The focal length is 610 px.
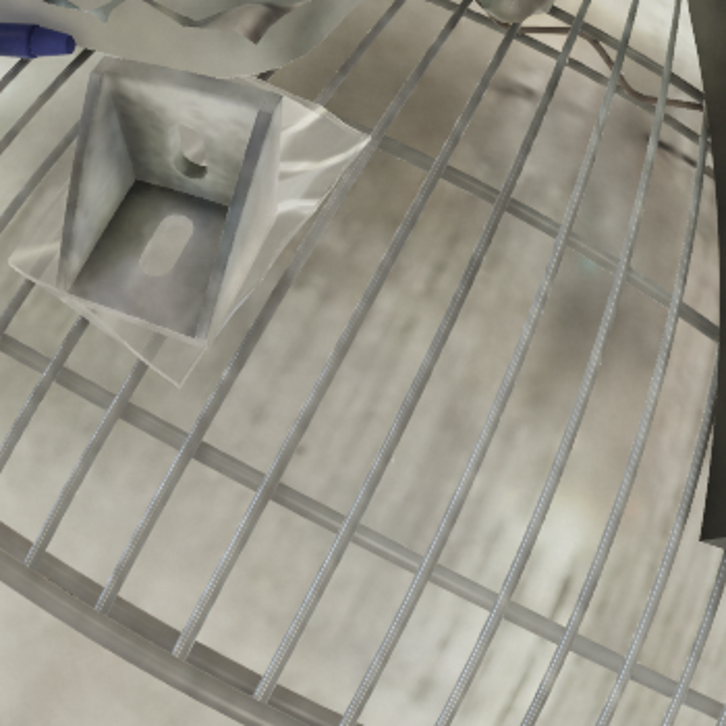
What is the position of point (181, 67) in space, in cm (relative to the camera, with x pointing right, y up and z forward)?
(-4.9, 8.7, 15.7)

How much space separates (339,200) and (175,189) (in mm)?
43

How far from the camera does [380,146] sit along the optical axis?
0.17m

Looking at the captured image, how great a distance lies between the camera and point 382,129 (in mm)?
170

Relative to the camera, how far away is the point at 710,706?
129 mm

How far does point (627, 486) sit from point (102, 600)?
0.13 meters

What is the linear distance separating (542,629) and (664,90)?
7.73 inches

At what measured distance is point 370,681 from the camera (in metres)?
0.12

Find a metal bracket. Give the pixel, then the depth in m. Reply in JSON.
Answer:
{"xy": [144, 198], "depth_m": 0.144}

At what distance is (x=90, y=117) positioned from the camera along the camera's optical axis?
0.11 m

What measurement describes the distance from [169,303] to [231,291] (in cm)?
1.5

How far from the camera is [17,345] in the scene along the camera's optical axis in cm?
13.6

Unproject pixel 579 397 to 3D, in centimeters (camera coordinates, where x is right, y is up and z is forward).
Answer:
(5.6, -0.8, 15.0)

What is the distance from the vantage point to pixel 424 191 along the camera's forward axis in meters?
0.16

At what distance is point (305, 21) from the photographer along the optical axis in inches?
5.98
